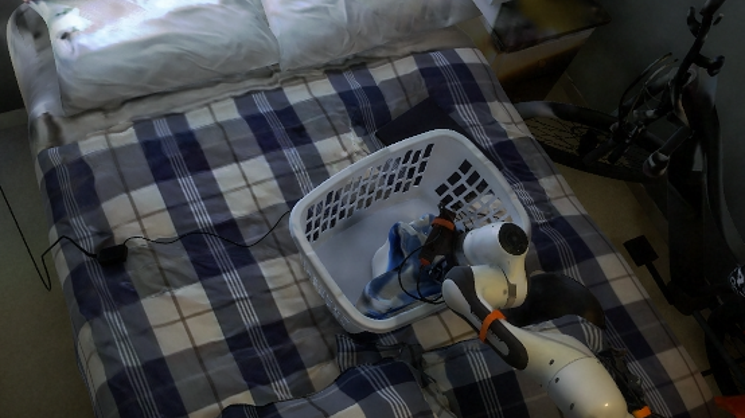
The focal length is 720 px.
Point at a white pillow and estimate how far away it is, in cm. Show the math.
Location: (186, 14)
Edges: (53, 54), (253, 3)
Apparent span = sqrt((253 - 53)^2 + (54 - 3)^2) = 206 px
Actual span: about 63.0 cm
Distance from the camera = focal length * actual span / apparent span = 720 * 63.0 / 206 = 220.2 cm
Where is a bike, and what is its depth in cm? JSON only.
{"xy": [695, 112], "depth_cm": 226.1}
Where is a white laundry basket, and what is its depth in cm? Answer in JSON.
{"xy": [331, 272], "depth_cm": 200.5}
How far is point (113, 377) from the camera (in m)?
1.769
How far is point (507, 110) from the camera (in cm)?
238.2
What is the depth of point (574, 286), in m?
1.955
